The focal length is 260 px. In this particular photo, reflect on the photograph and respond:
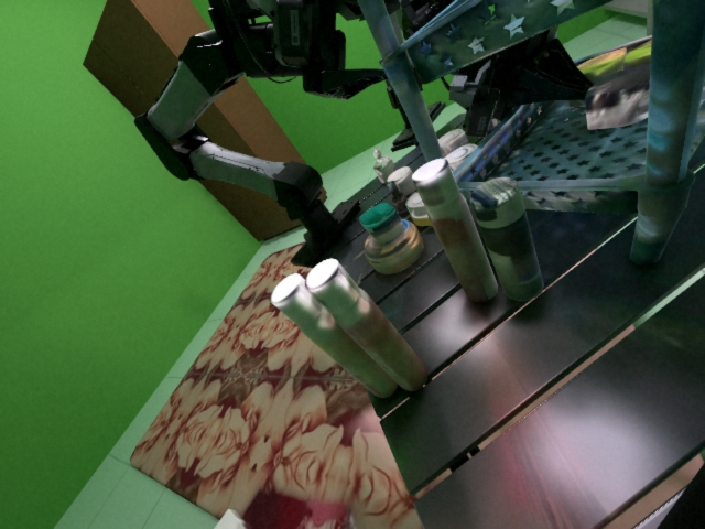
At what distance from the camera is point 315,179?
505mm

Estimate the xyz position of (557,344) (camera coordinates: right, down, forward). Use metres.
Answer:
(0.164, 0.064, 0.211)

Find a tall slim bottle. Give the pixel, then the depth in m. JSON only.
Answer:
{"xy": [396, 357], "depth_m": 0.215}

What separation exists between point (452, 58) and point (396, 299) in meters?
0.250

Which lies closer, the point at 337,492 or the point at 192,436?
the point at 337,492

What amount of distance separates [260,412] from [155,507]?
534 mm

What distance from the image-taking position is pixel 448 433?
209mm

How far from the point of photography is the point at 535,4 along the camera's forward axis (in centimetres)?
16.0

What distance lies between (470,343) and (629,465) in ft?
0.387

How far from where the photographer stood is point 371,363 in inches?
9.10

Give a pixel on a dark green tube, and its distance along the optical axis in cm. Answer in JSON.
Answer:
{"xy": [520, 270], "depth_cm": 22.4}

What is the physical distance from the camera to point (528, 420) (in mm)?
188

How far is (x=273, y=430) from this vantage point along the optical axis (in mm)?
940

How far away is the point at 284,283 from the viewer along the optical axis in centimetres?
19.4

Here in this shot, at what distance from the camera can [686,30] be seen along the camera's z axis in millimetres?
123

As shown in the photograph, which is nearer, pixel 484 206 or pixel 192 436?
pixel 484 206

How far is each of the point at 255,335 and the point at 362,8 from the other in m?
1.486

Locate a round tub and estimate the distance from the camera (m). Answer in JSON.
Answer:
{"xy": [383, 256], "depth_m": 0.362}

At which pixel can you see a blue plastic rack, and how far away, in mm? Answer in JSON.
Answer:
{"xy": [665, 120], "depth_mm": 148}

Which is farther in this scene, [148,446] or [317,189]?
[148,446]

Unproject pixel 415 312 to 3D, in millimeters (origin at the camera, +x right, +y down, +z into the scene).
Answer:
(75, 56, 312)
